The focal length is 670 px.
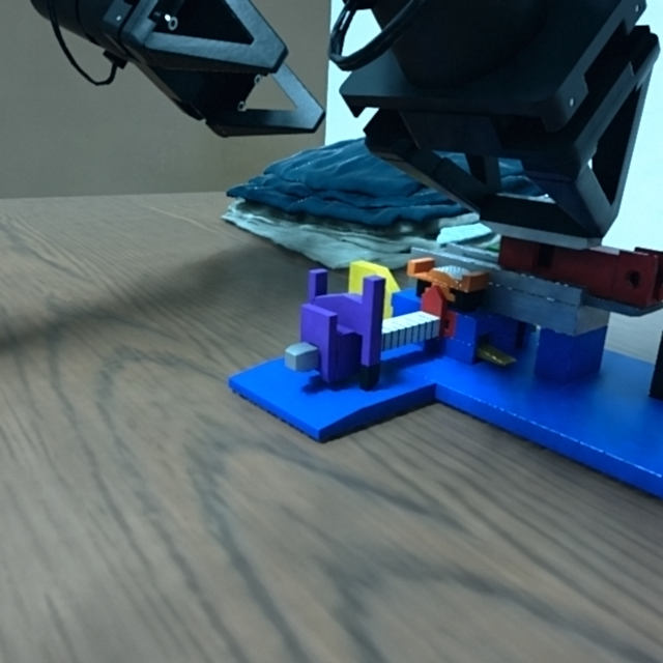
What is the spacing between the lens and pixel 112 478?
0.813 feet

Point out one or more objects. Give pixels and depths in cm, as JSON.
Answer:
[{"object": "orange ribbed block", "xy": [443, 276], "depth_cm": 35.2}, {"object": "ruler bar", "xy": [396, 335], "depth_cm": 33.1}, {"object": "purple pronged bracket", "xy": [318, 333], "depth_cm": 30.1}]

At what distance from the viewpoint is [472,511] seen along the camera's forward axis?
0.784 feet

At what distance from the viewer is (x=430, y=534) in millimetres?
225

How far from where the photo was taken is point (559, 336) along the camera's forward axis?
0.33 m

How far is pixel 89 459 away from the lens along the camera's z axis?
26.0 cm

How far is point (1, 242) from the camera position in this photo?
2.036ft

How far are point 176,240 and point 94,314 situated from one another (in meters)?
0.25

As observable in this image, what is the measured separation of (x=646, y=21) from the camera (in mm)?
682

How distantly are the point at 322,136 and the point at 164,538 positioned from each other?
1001 mm

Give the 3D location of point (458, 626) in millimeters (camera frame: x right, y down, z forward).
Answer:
(35, 81, 185)

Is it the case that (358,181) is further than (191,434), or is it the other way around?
(358,181)

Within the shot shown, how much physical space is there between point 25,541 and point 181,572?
0.05 meters

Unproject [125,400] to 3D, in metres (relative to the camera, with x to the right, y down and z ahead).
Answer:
(-0.095, 0.032, 0.312)

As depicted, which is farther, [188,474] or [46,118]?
[46,118]

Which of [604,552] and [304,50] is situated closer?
[604,552]

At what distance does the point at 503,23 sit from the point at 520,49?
12 millimetres

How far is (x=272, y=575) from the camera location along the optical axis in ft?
0.66
